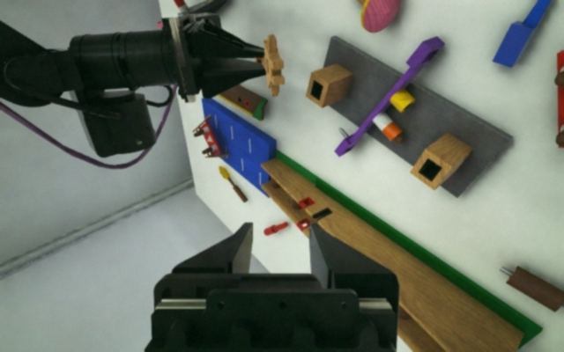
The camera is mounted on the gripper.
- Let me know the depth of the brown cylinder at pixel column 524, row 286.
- About 27.6 cm
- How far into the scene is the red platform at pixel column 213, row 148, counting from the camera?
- About 60.0 cm
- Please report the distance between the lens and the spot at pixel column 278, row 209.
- About 60.6 cm
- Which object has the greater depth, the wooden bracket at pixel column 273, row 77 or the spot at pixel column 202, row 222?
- The spot at pixel column 202, row 222
